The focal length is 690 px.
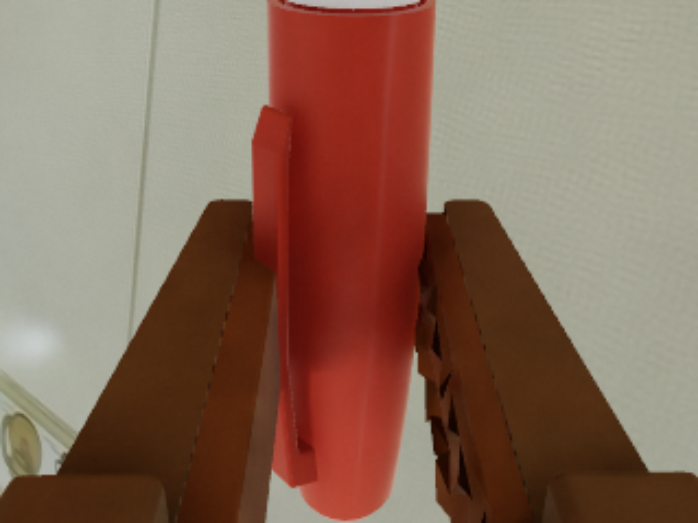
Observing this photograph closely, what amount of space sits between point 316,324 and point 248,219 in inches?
0.44

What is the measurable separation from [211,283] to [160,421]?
0.01m

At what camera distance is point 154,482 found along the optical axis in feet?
0.11

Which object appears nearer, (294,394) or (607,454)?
(607,454)

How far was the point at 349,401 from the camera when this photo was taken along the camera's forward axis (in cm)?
6.5

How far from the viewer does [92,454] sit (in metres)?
0.04

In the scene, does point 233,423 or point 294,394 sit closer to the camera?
point 233,423

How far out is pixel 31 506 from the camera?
32mm

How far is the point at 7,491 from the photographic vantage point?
1.28 inches

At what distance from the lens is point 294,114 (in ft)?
0.17

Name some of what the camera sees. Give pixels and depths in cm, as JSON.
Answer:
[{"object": "red cap", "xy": [344, 349], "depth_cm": 6.1}]

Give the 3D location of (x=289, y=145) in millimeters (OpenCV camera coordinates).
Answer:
(-4, -9, 51)

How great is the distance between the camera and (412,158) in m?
0.05

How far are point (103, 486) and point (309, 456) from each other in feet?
0.12

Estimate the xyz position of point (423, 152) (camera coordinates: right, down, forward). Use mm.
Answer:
(6, -9, 55)

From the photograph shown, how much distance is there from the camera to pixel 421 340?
0.208 ft
